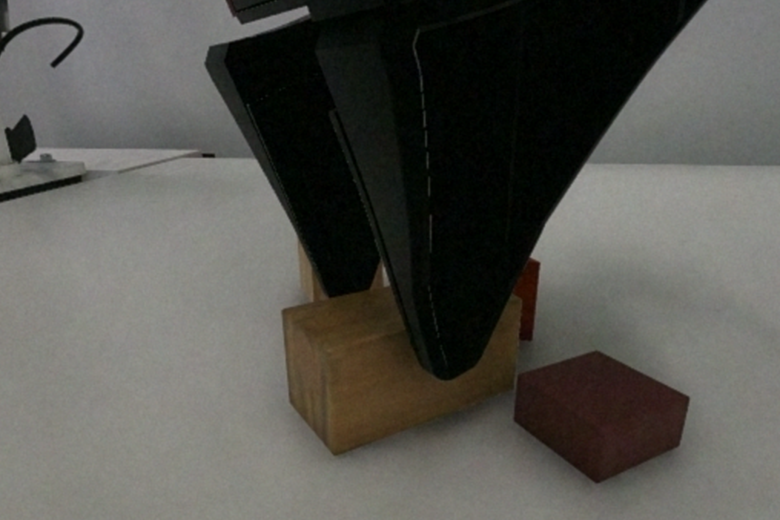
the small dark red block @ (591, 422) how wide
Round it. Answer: 0.04 metres
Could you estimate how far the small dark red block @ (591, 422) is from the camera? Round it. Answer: 0.12 metres
